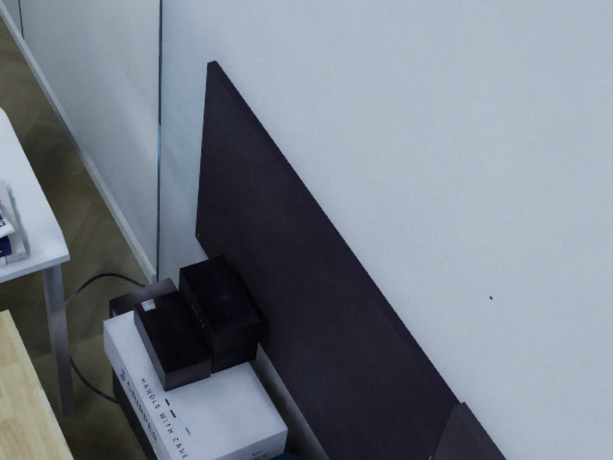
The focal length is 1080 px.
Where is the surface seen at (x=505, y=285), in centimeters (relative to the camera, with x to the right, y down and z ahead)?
(27.5, 7.7, 156.8)

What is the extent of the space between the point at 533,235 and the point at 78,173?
2.296m

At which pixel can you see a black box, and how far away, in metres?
(179, 350), 2.371 metres

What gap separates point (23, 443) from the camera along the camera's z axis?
2.114 metres

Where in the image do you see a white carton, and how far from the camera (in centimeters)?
(215, 414), 236.3 centimeters

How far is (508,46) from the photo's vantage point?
1380mm

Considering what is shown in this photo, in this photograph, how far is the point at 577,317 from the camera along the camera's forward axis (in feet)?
4.742

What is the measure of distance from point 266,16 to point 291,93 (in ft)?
0.486

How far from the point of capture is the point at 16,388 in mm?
2192

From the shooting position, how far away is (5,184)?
2.459m

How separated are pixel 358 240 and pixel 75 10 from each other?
5.053ft

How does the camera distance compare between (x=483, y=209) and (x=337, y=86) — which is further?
(x=337, y=86)

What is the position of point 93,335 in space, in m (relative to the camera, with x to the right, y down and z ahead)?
(-0.617, 0.307, 3.105)

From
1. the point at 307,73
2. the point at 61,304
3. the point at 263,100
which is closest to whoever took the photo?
the point at 307,73

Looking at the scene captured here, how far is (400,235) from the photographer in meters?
1.789

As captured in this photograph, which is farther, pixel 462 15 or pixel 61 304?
pixel 61 304

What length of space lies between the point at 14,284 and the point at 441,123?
196.0cm

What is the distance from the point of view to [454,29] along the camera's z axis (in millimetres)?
1468

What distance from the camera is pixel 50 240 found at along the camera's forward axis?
2.405 meters
